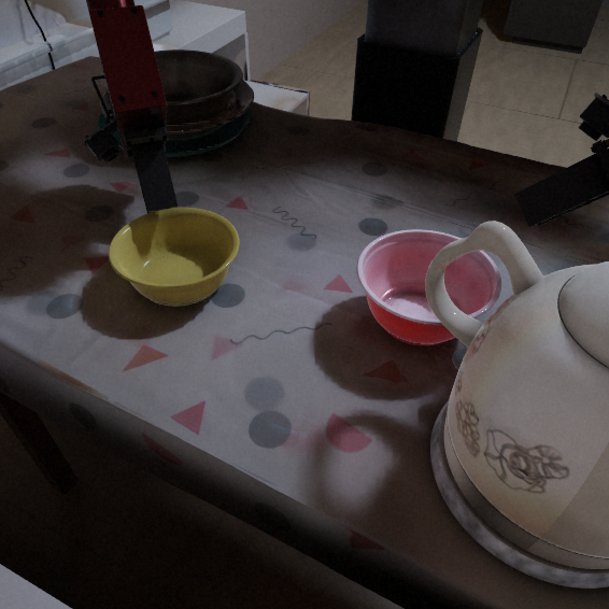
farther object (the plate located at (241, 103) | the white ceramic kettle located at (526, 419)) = the plate
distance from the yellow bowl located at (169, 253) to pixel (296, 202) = 16.1 cm
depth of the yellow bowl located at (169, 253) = 53.3 cm
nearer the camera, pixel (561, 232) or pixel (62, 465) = pixel (561, 232)
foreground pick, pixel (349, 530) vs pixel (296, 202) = pixel (349, 530)
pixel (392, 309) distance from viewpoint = 40.6 cm
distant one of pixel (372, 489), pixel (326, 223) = pixel (326, 223)
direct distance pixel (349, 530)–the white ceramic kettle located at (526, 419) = 14.6 cm
